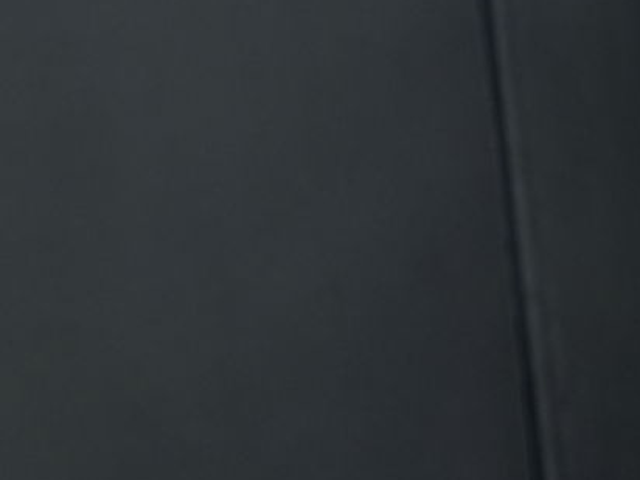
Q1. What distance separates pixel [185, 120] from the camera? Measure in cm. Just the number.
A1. 35

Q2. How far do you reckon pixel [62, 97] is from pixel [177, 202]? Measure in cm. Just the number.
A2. 3

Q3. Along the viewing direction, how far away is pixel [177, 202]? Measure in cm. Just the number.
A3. 35

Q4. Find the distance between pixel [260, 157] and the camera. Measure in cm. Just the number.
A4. 35

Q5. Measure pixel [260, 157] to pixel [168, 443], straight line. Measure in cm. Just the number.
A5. 6

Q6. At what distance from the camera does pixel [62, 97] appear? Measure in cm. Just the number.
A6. 34

